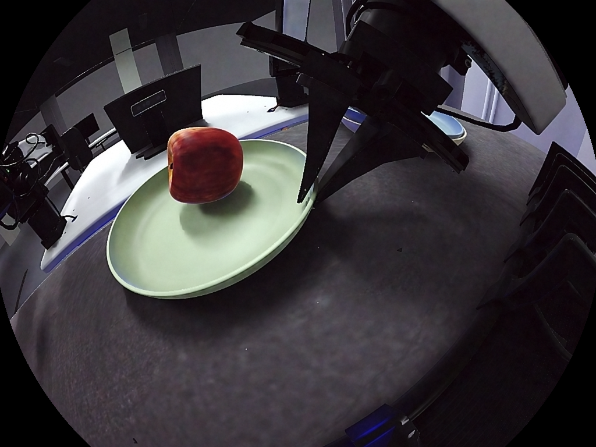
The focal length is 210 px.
What's the 3D distance pixel (275, 345) to pixel (400, 353)?
[A] 11.5 centimeters [B] 6.4 centimeters [C] 37.1 centimeters [D] 20.7 centimeters
B
How far does pixel (113, 250) lie from the point of view of this shot?
[A] 25.1 centimeters [B] 8.8 centimeters [C] 12.5 centimeters [D] 17.7 centimeters
C
What's the depth to the red apple at pixel (205, 180)?
[A] 5.4 centimeters [B] 8.9 centimeters [C] 3.3 centimeters [D] 14.6 centimeters
D
Estimate the distance between the camera and pixel (358, 156).
[A] 11.2 centimeters [B] 43.6 centimeters [C] 22.1 centimeters
A
How far off is pixel (113, 250) from the red apple at pixel (205, 180)?
[A] 2.2 centimeters [B] 4.7 centimeters [C] 10.1 centimeters
C
Tell me how far into the scene pixel (245, 39) sits, measured from the camera.
[A] 14.0 centimeters [B] 22.8 centimeters [C] 8.6 centimeters
C
What is the distance between the camera and pixel (359, 395)?
[A] 11.6 centimeters [B] 4.5 centimeters [C] 7.2 centimeters
C
Is it pixel (488, 224) or pixel (400, 353) that's farther from the camera?
[A] pixel (400, 353) [B] pixel (488, 224)
B
